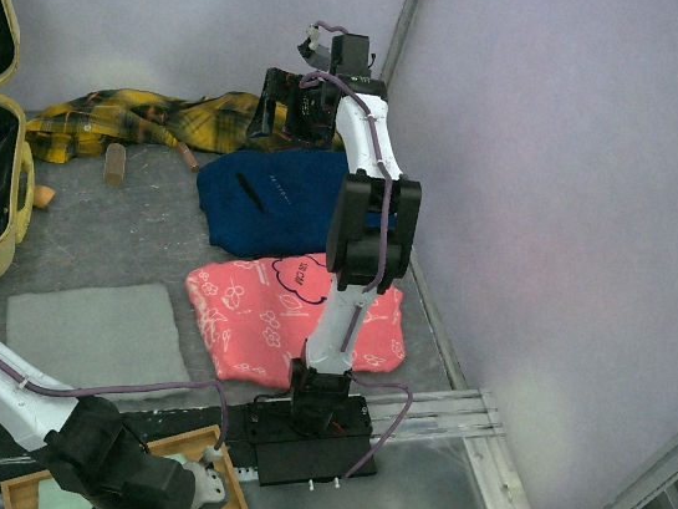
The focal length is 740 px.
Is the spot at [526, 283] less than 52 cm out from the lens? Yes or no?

no

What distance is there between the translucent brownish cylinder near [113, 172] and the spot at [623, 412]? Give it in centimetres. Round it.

98 cm

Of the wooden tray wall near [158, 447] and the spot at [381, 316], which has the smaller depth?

the wooden tray wall near [158, 447]

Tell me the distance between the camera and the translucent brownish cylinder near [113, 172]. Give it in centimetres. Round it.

140 cm

